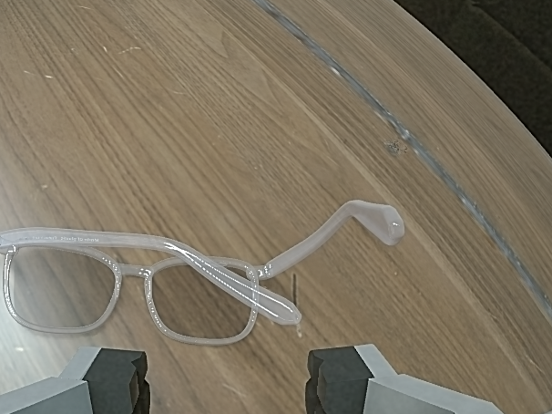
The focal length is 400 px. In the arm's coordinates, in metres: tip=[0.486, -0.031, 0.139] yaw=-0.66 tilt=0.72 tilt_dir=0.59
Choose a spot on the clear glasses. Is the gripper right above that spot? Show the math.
Clear glasses: at (55, 299)
Spot straight below the gripper: (166, 401)
Offset right in the image ≈ -0.059 m
Offset up in the image ≈ 0.044 m
Image right, in the arm's axes = (cos(yaw), sin(yaw)) = (cos(-0.66), sin(-0.66)) = (0.790, -0.613)
Image up, in the arm's axes = (-sin(yaw), cos(yaw)) = (0.613, 0.790)
Move = offset right × image right + offset up × image up = -0.059 × (0.790, -0.613) + 0.044 × (0.613, 0.790) = (-0.020, 0.071) m
Goal = tip + move = (0.486, -0.031) + (-0.020, 0.071) = (0.466, 0.040) m
Distance to move = √((-0.020)² + 0.071²) = 0.074 m
Lined up (within 0.02 m)? 0.074 ≥ 0.02, so no
